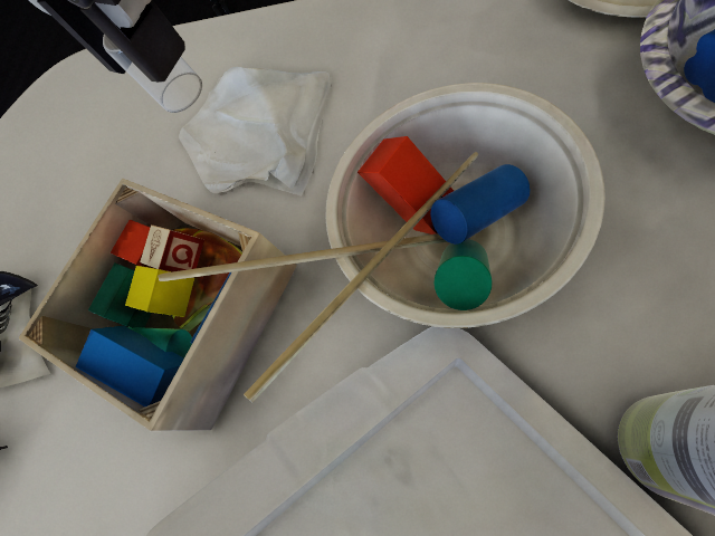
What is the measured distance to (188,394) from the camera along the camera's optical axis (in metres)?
0.260

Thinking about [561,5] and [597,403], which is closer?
[597,403]

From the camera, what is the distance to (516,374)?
0.258 m

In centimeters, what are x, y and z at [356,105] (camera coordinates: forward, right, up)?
(36.0, 0.0, 13.6)

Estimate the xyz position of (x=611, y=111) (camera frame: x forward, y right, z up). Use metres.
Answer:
(0.299, 0.176, 0.109)

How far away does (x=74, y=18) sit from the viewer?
16.7 cm

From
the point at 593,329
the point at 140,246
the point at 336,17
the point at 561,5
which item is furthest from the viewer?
the point at 336,17

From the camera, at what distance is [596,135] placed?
296 millimetres

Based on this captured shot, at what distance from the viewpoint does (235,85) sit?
391mm

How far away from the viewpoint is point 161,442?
304mm

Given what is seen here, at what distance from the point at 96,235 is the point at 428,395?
256 millimetres

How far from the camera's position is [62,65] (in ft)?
1.621

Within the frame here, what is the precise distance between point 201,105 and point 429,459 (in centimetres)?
36.8

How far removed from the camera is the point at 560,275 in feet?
0.700

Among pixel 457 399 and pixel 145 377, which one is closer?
pixel 457 399

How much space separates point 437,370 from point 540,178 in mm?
138

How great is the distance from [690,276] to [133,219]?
37.8 cm
